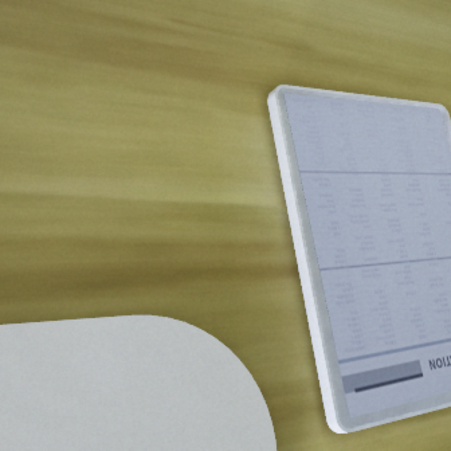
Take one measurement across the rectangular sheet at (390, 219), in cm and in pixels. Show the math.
Physical size ≈ 20.7 cm
Edges: (366, 102), (428, 397)
Size in pixels = sqrt((428 - 366)^2 + (397 - 102)^2) = 301 px
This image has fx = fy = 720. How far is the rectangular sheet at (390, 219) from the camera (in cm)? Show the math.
Distance = focal length * physical size / size in pixels = 720 * 20.7 / 301 = 49.5 cm
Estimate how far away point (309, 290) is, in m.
0.430
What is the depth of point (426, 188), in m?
0.522
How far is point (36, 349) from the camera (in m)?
0.335
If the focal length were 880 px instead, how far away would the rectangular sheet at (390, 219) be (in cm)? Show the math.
Distance = focal length * physical size / size in pixels = 880 * 20.7 / 301 = 60.5 cm
